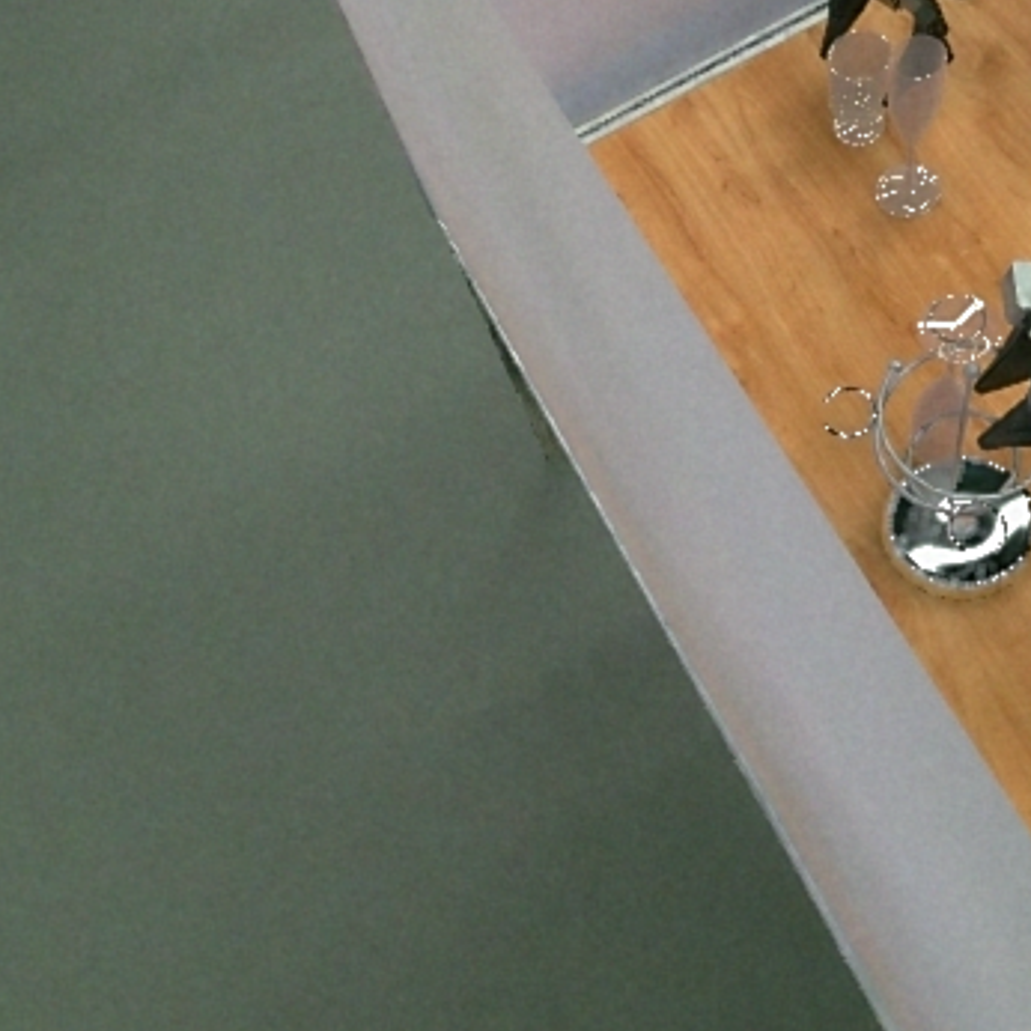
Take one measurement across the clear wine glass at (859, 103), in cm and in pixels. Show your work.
Physical size ≈ 12.6 cm
Edge pixels: (859, 29), (859, 146)
Size in the image = 146 - 29 = 117 px
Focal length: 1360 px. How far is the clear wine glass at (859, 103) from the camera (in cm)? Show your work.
Distance = focal length × physical size / size in the image = 1360 × 12.6 / 117 = 146.5 cm
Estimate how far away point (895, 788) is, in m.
0.538
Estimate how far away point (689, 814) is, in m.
2.060
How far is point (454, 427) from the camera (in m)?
2.393
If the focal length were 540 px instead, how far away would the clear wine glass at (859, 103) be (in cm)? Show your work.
Distance = focal length × physical size / size in the image = 540 × 12.6 / 117 = 58.2 cm
